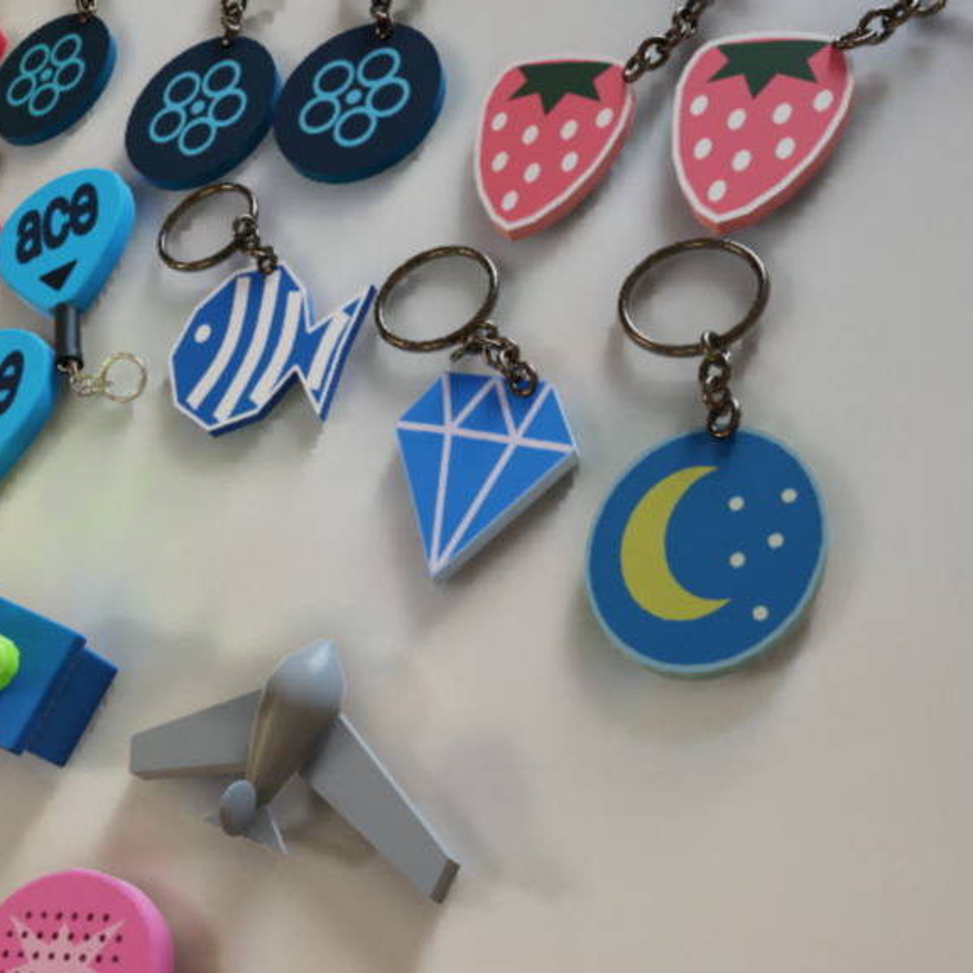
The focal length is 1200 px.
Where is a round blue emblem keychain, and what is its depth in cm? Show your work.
Location: (213, 129)
Endpoints: (145, 178), (263, 47)
Size in the image = √((263 - 145)² + (178 - 47)²) = 176 px
Actual size ≈ 5.1 cm
Depth = focal length × actual size / size in the image = 1200 × 5.1 / 176 = 34.8 cm
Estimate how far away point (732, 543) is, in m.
0.210
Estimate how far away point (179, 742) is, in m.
0.237
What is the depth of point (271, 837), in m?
0.215
